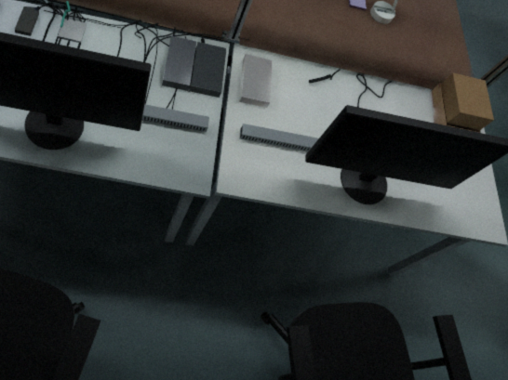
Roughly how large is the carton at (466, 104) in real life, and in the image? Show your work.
Physical size ≈ 23.5 cm
Edges: (462, 75), (471, 128)
Size in the image = √((471 − 462)² + (128 − 75)²) = 54 px
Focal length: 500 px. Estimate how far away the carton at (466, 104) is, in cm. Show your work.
Depth = focal length × physical size / size in the image = 500 × 23.5 / 54 = 217.6 cm
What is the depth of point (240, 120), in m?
1.983
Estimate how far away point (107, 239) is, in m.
2.356
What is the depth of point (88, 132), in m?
1.796
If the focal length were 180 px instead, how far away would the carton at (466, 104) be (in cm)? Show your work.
Depth = focal length × physical size / size in the image = 180 × 23.5 / 54 = 78.3 cm
